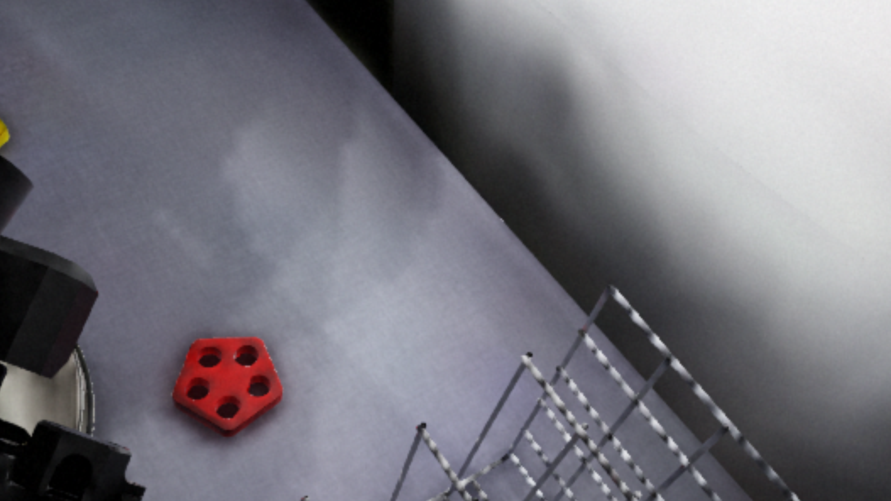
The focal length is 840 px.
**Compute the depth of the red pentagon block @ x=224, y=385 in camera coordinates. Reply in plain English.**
Its depth is about 41.6 centimetres.

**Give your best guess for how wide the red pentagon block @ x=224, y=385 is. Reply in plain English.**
About 5.3 centimetres, judging by the image.

